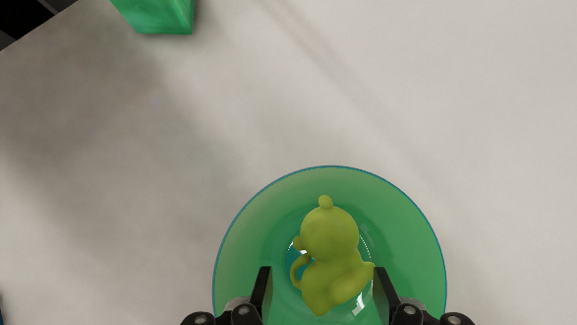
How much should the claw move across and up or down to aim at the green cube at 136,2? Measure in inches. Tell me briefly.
Move the gripper 6.1 in to the left and 7.6 in up.
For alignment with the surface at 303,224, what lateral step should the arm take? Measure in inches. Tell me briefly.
Should be 0.5 in to the left.
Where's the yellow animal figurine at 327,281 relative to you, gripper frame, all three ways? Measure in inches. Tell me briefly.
That's 0.3 in to the right, 1.3 in down and 1.6 in forward.
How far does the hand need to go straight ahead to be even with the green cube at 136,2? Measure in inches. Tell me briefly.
4.0 in or so.
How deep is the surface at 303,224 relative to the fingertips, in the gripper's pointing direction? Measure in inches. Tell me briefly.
Something like 2.3 in.
